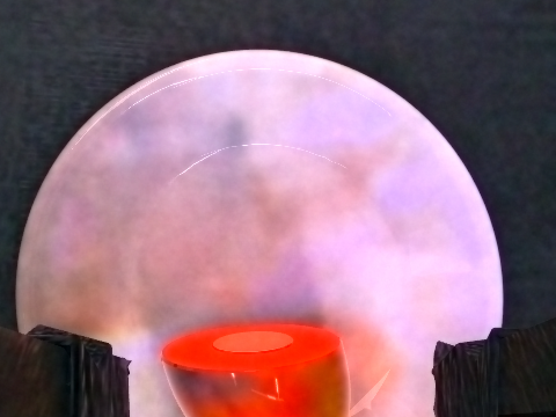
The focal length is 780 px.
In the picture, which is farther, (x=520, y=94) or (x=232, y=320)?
(x=520, y=94)

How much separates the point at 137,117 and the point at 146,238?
0.03 meters

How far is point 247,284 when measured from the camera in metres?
0.16

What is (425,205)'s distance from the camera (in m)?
0.17

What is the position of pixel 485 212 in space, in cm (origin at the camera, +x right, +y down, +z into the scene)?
(4.5, 0.1, 16.7)

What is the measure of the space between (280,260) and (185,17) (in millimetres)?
59

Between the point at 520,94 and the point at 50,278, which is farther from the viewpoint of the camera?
the point at 520,94

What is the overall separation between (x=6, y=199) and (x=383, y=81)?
8.8cm

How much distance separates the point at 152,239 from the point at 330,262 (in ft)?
0.13

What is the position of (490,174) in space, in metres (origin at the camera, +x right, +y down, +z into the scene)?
(0.050, -0.008, 0.182)

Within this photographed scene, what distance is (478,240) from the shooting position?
16.6 cm

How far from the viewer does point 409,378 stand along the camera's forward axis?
0.16 metres

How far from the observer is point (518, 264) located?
17.9cm

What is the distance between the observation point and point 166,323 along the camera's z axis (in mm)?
160

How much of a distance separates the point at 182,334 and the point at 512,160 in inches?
3.42

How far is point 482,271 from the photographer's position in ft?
0.54

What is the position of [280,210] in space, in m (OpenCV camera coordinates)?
(0.001, 0.000, 0.168)

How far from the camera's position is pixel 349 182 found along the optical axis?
0.17 metres

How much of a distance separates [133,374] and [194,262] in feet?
0.09

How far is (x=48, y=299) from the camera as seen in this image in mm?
150
